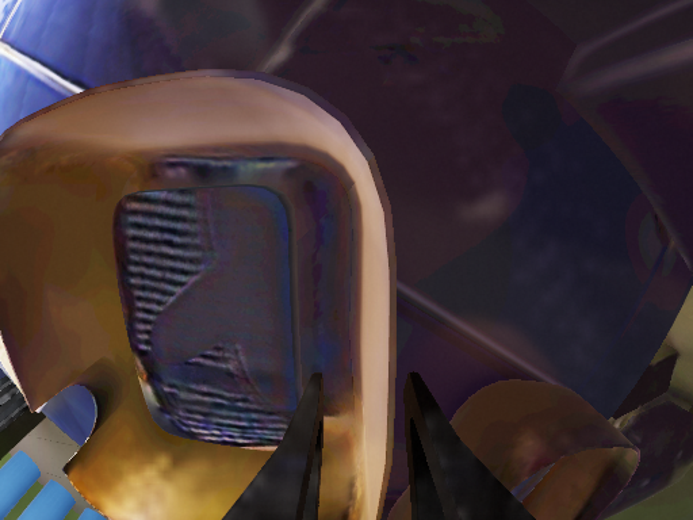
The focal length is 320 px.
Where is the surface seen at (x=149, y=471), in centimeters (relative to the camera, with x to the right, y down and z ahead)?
(-11.6, 12.5, 13.8)

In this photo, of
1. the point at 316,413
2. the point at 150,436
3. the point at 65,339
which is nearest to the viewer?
the point at 316,413

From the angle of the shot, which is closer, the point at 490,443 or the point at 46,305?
the point at 46,305

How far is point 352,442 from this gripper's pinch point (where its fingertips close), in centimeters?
9.8

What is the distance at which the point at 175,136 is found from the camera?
0.113 meters

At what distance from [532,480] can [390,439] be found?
183 millimetres

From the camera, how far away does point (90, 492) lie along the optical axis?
9.7cm

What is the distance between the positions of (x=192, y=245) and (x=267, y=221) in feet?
0.125

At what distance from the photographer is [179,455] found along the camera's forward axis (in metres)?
0.161

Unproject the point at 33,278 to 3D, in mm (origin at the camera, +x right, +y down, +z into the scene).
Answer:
(-137, 8, 95)

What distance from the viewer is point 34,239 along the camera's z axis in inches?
3.78

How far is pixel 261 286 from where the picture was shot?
0.465ft

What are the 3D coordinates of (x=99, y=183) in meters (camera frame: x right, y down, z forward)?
(-0.133, -0.041, 0.137)

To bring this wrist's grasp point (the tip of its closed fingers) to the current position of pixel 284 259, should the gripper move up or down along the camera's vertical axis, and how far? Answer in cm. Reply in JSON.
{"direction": "up", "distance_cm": 4.3}

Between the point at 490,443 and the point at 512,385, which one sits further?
the point at 512,385

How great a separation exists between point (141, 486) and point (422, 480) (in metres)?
0.157

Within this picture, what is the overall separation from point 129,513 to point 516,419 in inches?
8.22

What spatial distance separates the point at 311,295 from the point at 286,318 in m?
0.024

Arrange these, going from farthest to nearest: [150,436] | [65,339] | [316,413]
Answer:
[150,436]
[65,339]
[316,413]

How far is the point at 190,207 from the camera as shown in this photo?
0.439 feet

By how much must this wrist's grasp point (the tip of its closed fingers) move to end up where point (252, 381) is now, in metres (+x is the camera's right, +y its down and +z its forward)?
(-0.054, 0.019, 0.044)

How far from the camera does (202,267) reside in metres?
0.140

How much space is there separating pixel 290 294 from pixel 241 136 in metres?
0.072

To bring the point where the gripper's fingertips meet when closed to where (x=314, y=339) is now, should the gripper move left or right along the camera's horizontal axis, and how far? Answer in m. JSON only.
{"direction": "left", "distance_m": 0.024}

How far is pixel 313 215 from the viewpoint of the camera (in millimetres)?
157

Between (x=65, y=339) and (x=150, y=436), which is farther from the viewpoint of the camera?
(x=150, y=436)

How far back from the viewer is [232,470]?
16.0 cm
